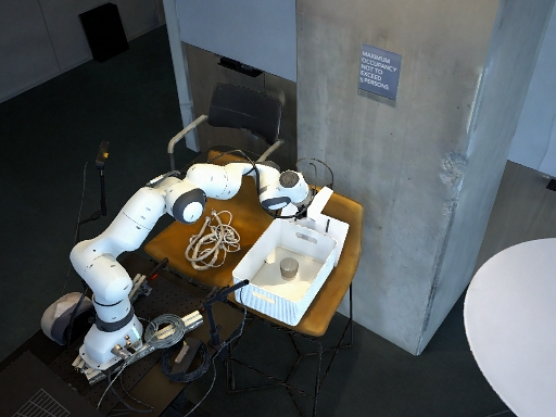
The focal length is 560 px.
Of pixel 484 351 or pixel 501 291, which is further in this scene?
pixel 501 291

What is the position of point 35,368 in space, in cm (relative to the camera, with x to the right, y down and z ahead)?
(-78.5, 51.8, 181.1)

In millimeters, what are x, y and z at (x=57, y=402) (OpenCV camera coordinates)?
(-679, 595, 1720)

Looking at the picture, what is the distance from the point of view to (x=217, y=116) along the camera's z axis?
3361 millimetres

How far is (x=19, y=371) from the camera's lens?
1805 millimetres

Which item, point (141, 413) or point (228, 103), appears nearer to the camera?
point (141, 413)

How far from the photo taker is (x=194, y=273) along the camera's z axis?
238.6cm

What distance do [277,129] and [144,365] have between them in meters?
1.662

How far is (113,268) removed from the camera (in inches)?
66.12

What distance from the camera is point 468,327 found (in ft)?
5.668

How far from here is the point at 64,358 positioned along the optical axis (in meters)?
1.948

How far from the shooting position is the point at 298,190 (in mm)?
1991

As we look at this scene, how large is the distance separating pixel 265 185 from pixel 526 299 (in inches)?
37.49

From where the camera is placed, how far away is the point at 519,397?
5.085 ft

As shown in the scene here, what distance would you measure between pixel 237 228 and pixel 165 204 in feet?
2.781

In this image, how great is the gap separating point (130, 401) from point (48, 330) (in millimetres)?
403

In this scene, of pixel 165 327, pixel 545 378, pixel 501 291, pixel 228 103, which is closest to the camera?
pixel 545 378
